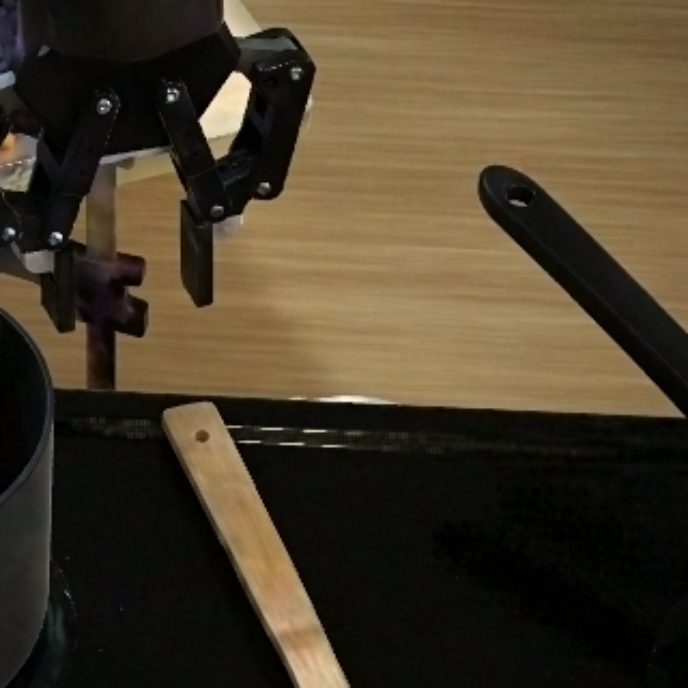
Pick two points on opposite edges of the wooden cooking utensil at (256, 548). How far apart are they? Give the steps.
Physical size: about 2.4 cm
Edge pixels: (230, 562), (279, 537)
Apparent size = sqrt((279 - 230)^2 + (562 - 537)^2) = 55 px
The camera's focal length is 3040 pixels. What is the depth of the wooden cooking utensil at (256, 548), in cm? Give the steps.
Distance from the camera = focal length * physical size / apparent size = 3040 * 2.4 / 55 = 132.7 cm
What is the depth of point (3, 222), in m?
1.102
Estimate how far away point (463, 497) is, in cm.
133.0
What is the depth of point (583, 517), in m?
1.323
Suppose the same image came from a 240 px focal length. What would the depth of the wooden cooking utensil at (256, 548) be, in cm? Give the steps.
Distance from the camera = focal length * physical size / apparent size = 240 * 2.4 / 55 = 10.5 cm
